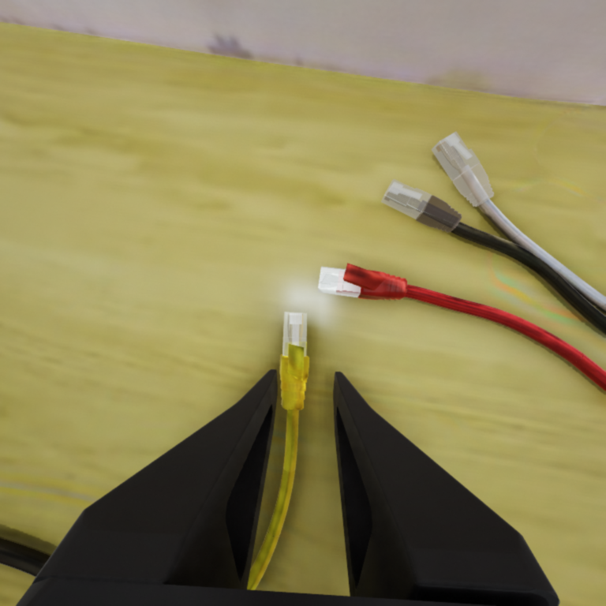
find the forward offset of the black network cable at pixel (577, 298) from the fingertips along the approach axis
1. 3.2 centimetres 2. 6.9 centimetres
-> 1
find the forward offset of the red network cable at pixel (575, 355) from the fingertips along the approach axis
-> 1.6 centimetres
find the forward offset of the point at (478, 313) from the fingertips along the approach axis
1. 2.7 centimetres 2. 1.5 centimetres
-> 1
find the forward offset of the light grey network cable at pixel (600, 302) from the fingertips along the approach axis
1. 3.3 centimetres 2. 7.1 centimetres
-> 1
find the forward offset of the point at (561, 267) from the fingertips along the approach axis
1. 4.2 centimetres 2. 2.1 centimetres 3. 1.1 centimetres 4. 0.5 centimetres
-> 1
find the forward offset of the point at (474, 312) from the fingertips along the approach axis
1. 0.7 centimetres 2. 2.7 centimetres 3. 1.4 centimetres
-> 2
